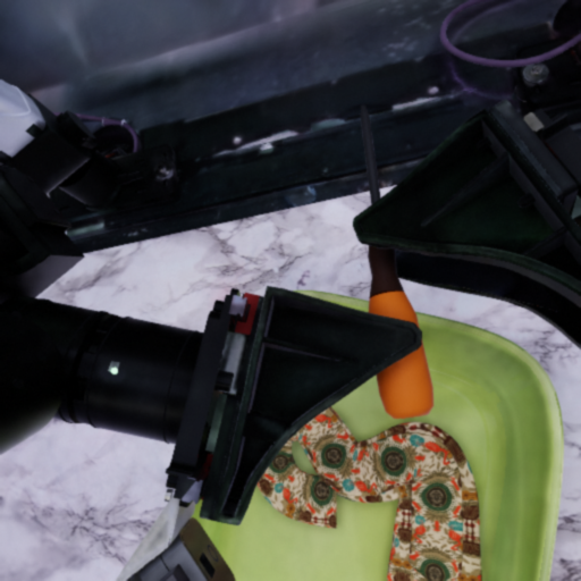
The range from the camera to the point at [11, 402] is 148 millimetres.
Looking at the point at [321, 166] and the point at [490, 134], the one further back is the point at [321, 166].
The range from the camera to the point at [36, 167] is 416 millimetres.
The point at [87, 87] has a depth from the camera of 616 millimetres.
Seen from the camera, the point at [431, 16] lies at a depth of 516 millimetres.
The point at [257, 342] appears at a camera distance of 190 millimetres.
